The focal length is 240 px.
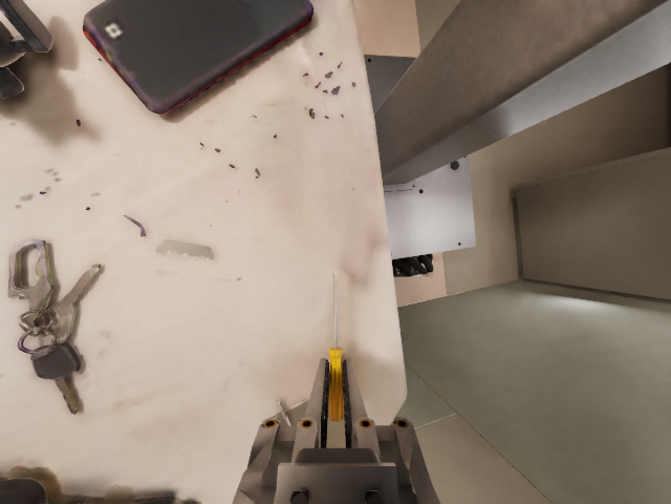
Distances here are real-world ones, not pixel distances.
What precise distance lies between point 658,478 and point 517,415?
146 millimetres

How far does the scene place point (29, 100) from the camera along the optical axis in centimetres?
17.9

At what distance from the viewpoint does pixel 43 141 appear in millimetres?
181

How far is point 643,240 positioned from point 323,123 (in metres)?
1.127

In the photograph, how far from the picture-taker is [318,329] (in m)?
0.236

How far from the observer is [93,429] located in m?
0.196

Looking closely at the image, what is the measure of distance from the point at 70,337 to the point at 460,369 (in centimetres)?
65.9

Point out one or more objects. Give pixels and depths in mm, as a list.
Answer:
- grey jagged blade (177,245): 203 mm
- red phone (229,74): 204 mm

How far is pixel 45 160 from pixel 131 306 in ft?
0.414

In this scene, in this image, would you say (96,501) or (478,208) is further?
(478,208)

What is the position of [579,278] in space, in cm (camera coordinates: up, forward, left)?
(-10.5, 94.4, -95.7)

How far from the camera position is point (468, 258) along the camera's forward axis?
3.712ft

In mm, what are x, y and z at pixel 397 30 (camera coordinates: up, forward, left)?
(923, 1006, -261)

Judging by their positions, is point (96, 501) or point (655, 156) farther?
point (655, 156)

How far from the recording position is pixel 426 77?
0.346 m

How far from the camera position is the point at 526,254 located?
1129 millimetres

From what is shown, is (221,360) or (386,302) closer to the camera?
(221,360)

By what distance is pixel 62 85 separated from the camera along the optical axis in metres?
0.183
